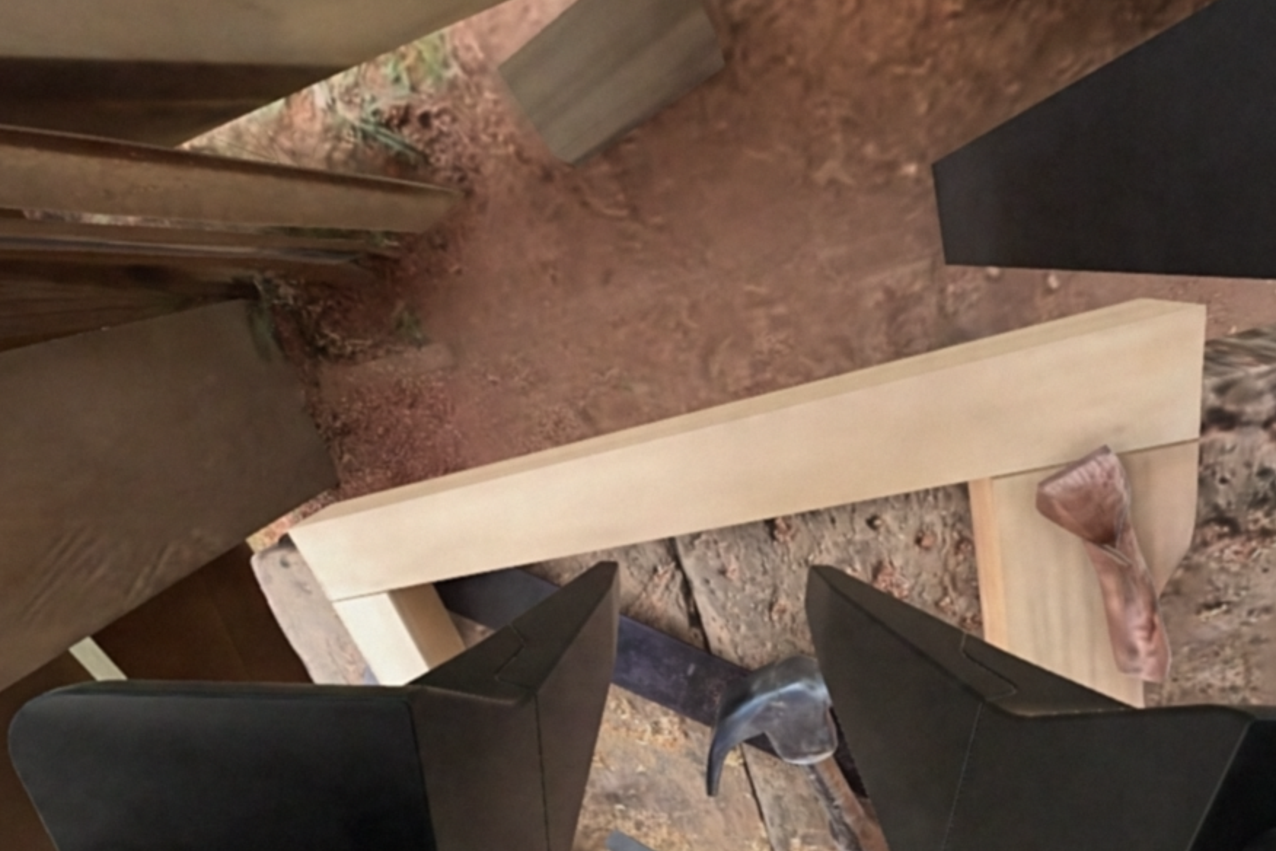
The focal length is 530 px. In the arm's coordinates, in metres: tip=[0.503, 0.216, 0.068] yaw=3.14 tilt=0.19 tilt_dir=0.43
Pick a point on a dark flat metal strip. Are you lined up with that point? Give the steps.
Dark flat metal strip: pixel (660, 682)
Where the gripper would land: (738, 431)
Error right in the picture ≈ -0.036 m
Error up in the picture ≈ -0.165 m
Picture right, in the arm's axes = (cos(yaw), sin(yaw)) = (cos(3.14), sin(3.14)) = (-1.000, 0.002)
Picture up, in the arm's axes = (-sin(yaw), cos(yaw)) = (-0.002, -1.000)
Move = error right · picture right + error up · picture up = -0.036 · (-1.000, 0.002) + (-0.165) · (-0.002, -1.000) = (0.036, 0.165) m
Target = tip + move = (0.503, 0.216) + (0.036, 0.165) = (0.539, 0.381) m
Length of the move = √(0.036² + 0.165²) = 0.169 m
Lined up (within 0.02 m)? 0.169 ≥ 0.02, so no
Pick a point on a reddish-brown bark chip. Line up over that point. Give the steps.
Reddish-brown bark chip: pixel (1103, 515)
Where the gripper would land: (738, 431)
Error right in the picture ≈ 0.126 m
Error up in the picture ≈ -0.018 m
Picture right, in the arm's axes = (cos(yaw), sin(yaw)) = (cos(3.14), sin(3.14)) = (-1.000, 0.002)
Picture up, in the arm's axes = (-sin(yaw), cos(yaw)) = (-0.002, -1.000)
Move = error right · picture right + error up · picture up = 0.126 · (-1.000, 0.002) + (-0.018) · (-0.002, -1.000) = (-0.126, 0.018) m
Target = tip + move = (0.503, 0.216) + (-0.126, 0.018) = (0.377, 0.234) m
Length of the move = √((-0.126)² + 0.018²) = 0.127 m
Lined up before moving (within 0.02 m)? 0.127 ≥ 0.02, so no
